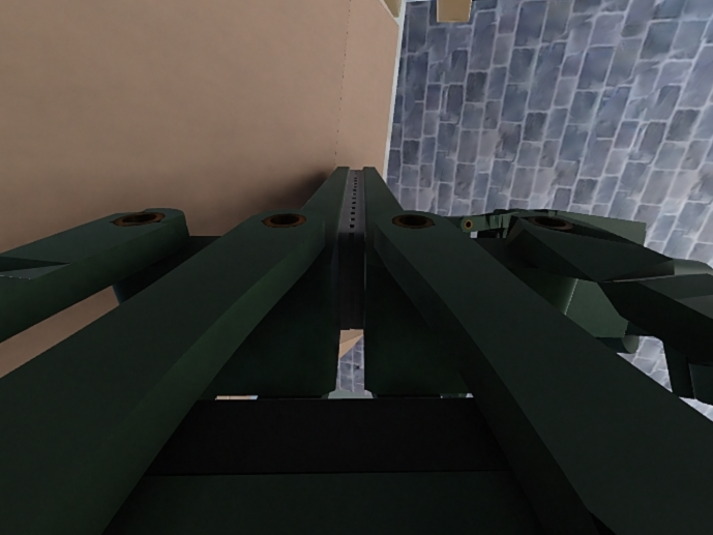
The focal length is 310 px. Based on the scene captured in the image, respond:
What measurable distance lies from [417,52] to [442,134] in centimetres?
23.6

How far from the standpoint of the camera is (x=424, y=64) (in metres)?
0.869

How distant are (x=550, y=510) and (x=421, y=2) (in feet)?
3.578

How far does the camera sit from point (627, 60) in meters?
0.730

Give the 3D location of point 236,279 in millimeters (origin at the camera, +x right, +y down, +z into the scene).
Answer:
(-11, 1, 29)

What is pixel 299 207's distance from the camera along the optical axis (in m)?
0.111

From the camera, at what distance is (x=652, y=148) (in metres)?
0.794

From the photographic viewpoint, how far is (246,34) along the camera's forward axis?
88 mm

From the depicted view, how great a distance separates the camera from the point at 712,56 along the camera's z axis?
0.682 meters

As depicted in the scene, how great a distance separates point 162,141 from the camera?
8.0cm

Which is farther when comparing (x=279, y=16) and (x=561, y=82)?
(x=561, y=82)

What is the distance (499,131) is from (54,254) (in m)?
1.049

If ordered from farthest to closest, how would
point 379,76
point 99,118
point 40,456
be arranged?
point 379,76
point 99,118
point 40,456

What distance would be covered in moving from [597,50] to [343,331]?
1.039 m

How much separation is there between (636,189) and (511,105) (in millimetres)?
437

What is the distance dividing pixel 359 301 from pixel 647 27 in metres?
1.112

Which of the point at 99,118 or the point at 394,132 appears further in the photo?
the point at 394,132

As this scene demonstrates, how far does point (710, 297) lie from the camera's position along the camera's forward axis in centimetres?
2.6

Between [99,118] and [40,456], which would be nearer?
[40,456]

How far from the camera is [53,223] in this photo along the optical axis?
0.070m

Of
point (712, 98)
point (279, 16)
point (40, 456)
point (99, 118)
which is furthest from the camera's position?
point (712, 98)

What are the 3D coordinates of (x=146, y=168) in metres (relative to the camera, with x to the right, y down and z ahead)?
(-0.052, -0.025, 0.079)

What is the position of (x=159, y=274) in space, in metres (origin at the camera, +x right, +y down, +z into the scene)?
(-0.026, 0.001, 0.042)
